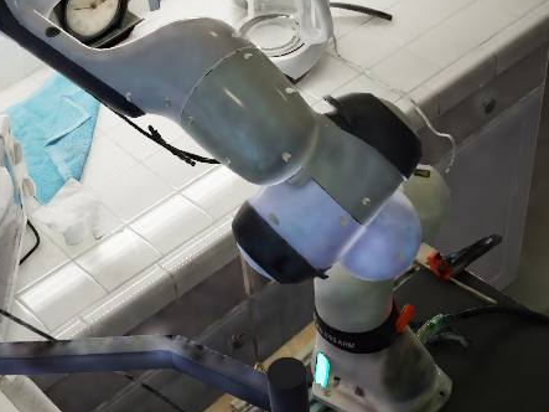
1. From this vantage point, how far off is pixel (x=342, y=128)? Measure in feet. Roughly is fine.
approx. 3 ft
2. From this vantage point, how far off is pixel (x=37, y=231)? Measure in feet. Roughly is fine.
approx. 6 ft
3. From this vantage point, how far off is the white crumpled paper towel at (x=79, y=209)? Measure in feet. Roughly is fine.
approx. 6 ft
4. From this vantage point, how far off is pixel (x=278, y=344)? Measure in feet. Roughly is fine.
approx. 7 ft
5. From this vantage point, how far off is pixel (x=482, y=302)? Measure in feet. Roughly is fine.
approx. 6 ft
